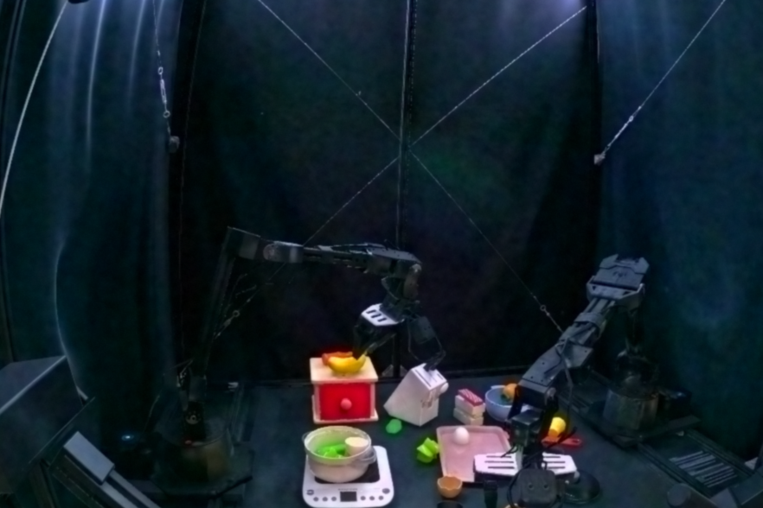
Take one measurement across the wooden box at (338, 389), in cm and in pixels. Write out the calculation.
Real size ≈ 13.7 cm
Edges: (314, 391), (374, 388)
Apparent size = √((374 − 314)² + (391 − 388)²) = 60 px
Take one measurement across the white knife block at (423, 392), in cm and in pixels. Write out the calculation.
Real size ≈ 13.9 cm
Edges: (403, 420), (438, 372)
Apparent size = √((438 − 403)² + (420 − 372)²) = 59 px
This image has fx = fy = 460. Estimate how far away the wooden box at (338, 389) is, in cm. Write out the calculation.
Depth = focal length × real size ÷ apparent size = 460 × 13.7 ÷ 60 = 105.0 cm
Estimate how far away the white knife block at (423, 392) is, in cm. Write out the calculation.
Depth = focal length × real size ÷ apparent size = 460 × 13.9 ÷ 59 = 108.4 cm
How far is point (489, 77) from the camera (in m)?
1.176
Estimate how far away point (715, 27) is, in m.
0.799
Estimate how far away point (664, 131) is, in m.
1.025
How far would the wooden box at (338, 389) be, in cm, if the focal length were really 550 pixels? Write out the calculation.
Depth = focal length × real size ÷ apparent size = 550 × 13.7 ÷ 60 = 125.6 cm
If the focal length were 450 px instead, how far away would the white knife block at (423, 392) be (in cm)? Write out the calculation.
Depth = focal length × real size ÷ apparent size = 450 × 13.9 ÷ 59 = 106.0 cm
